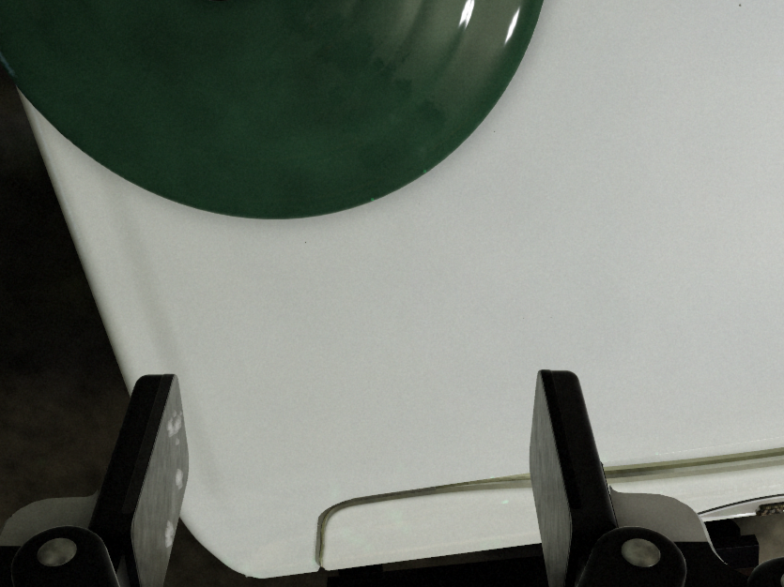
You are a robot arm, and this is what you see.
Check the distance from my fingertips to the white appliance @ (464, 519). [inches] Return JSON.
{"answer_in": 16.9}

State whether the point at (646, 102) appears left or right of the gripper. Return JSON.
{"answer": "right"}

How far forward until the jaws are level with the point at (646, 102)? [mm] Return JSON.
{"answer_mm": 283}

